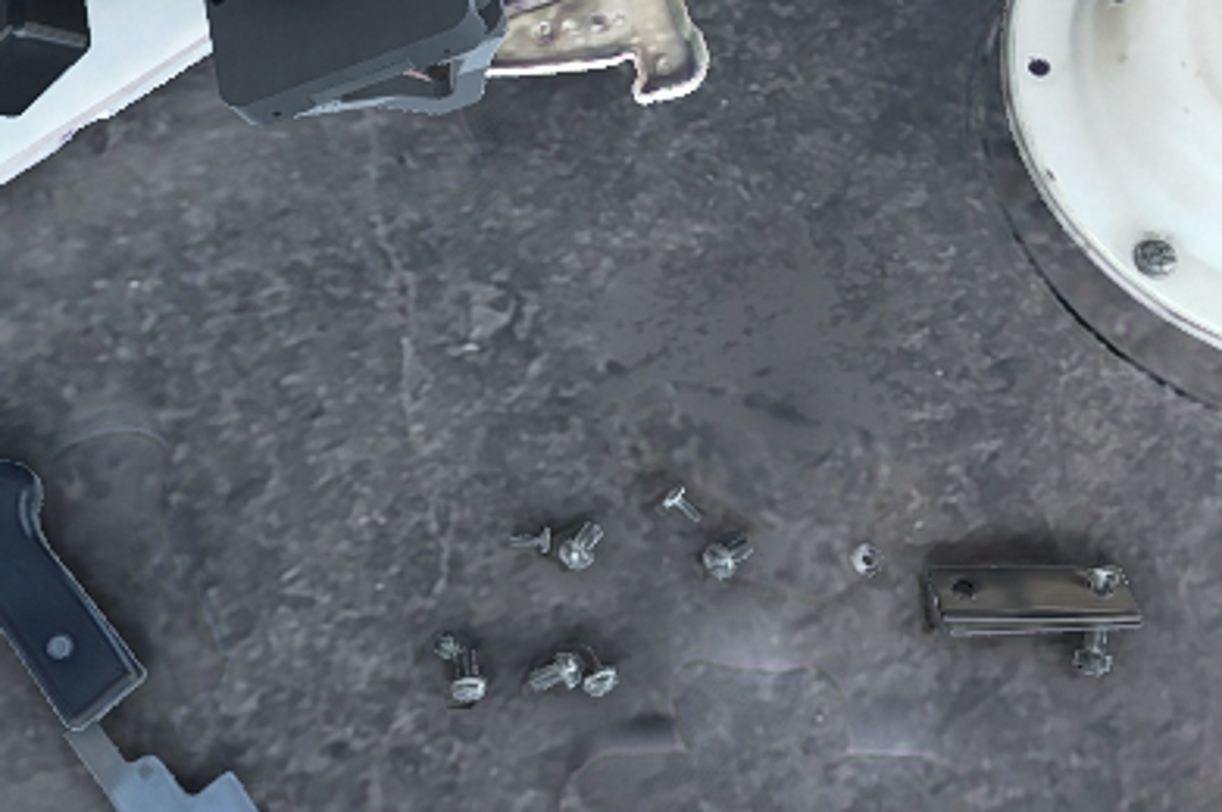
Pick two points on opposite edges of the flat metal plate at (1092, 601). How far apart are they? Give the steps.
Actual size ≈ 5.9 cm
Edge pixels: (944, 619), (1139, 619)
Apparent size = 1139 - 944 = 195 px
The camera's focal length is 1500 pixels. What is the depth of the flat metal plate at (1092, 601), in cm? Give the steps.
Distance from the camera = focal length × actual size / apparent size = 1500 × 5.9 / 195 = 45.4 cm
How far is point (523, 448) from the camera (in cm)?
48.4
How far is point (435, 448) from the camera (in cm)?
48.4
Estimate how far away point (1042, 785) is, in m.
0.449
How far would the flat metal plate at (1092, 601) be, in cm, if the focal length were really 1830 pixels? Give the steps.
Distance from the camera = focal length × actual size / apparent size = 1830 × 5.9 / 195 = 55.4 cm
